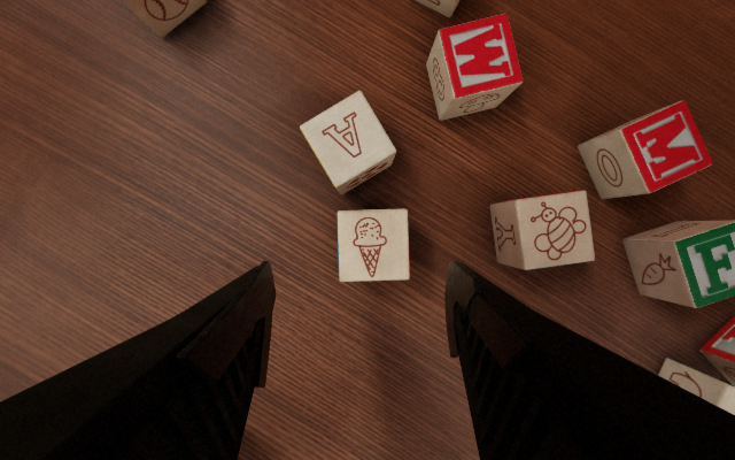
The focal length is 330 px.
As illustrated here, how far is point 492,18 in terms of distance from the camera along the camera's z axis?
0.139 meters

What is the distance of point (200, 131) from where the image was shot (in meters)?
0.170

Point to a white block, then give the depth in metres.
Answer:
(372, 258), 0.140 metres

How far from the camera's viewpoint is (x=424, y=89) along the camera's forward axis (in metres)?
0.170

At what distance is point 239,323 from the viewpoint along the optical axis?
0.249 ft

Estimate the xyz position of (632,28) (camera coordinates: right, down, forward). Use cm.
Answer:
(13.4, -10.2, 17.0)

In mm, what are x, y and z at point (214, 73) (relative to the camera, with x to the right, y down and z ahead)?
(-78, -79, 170)

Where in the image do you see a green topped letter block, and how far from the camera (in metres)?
(709, 255), 0.140 metres

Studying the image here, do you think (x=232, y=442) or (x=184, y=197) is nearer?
(x=232, y=442)

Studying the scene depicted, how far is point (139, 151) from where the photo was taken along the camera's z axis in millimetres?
170

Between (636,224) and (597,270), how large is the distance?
0.101ft

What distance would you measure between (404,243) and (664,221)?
0.140m

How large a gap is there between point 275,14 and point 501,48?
4.41 inches

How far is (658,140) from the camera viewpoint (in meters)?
0.140

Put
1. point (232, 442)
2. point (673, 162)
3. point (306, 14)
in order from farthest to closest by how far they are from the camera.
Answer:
1. point (306, 14)
2. point (673, 162)
3. point (232, 442)

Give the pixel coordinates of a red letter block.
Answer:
[476,82]

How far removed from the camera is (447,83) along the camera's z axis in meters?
0.144

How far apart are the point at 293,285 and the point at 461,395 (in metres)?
0.102

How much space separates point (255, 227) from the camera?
0.170 m

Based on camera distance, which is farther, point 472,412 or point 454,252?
point 454,252
